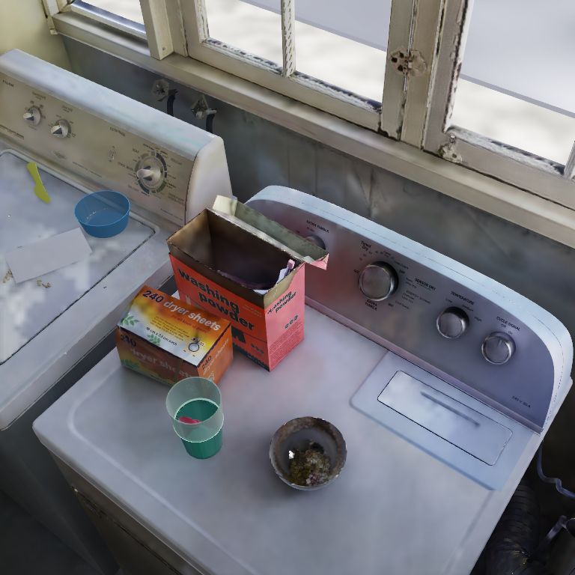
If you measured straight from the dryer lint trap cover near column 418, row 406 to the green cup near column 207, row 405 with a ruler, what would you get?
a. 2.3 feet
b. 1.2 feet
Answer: b
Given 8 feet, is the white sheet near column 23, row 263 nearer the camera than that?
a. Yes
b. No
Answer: a
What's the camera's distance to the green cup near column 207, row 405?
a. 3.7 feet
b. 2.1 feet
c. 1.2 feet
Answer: a
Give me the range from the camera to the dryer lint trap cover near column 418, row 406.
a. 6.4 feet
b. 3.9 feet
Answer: b
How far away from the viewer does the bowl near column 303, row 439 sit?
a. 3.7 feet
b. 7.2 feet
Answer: a
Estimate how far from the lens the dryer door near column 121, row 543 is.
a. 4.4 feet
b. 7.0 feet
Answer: a
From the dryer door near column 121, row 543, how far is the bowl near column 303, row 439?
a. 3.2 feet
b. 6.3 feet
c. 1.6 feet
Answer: c
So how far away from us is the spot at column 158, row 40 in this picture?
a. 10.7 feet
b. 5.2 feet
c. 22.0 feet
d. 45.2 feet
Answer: b
